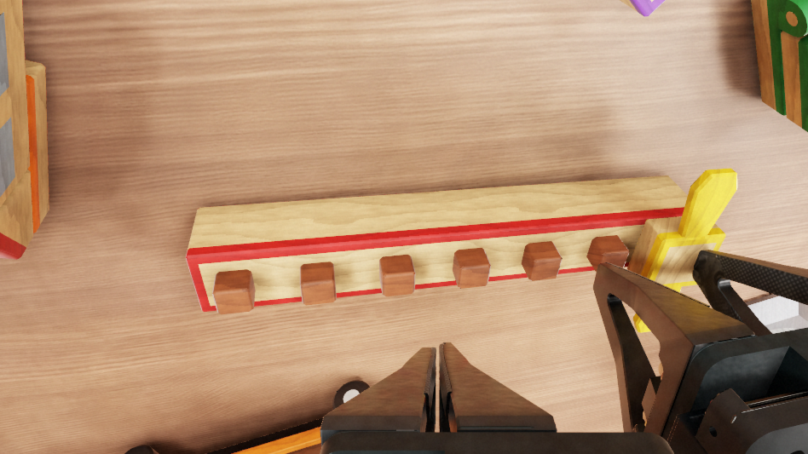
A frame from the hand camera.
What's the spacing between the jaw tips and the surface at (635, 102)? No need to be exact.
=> approx. 0.14m
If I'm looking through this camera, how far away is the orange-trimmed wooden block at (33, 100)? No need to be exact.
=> approx. 0.17m
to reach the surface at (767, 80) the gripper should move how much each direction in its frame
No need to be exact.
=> right 0.15m, up 0.09m, forward 0.08m
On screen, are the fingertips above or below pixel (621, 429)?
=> above
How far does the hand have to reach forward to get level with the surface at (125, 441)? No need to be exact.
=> approx. 0.10m
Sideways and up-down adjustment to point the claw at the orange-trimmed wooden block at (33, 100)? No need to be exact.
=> left 0.13m, up 0.09m
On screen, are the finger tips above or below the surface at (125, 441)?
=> above
